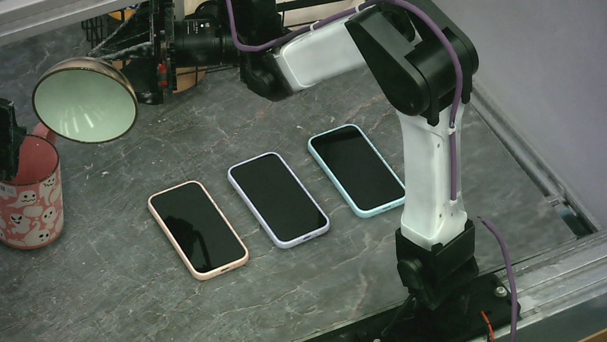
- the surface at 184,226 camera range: 2.38 meters
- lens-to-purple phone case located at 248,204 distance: 2.42 meters
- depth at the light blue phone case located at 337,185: 2.44 meters
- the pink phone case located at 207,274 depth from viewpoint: 2.33 meters
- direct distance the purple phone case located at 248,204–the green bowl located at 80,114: 0.27 meters
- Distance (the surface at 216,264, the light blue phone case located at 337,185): 0.21 meters
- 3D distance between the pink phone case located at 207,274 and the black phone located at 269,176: 0.18 meters
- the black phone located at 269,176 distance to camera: 2.45 meters
